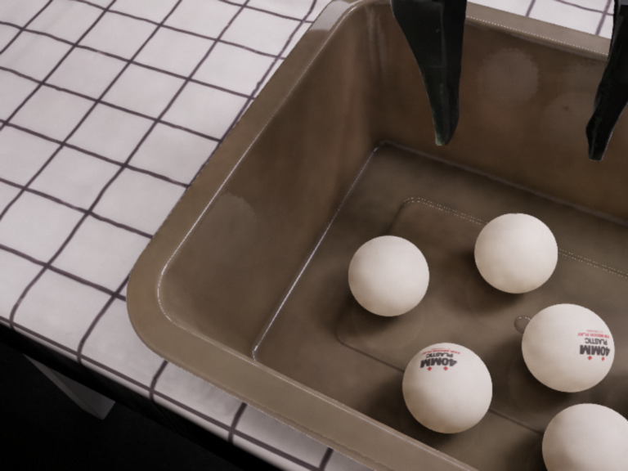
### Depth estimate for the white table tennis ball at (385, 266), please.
336 mm

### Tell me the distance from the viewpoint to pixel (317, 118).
365 mm

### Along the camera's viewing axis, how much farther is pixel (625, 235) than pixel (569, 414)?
82 mm

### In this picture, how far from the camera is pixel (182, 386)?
357 mm

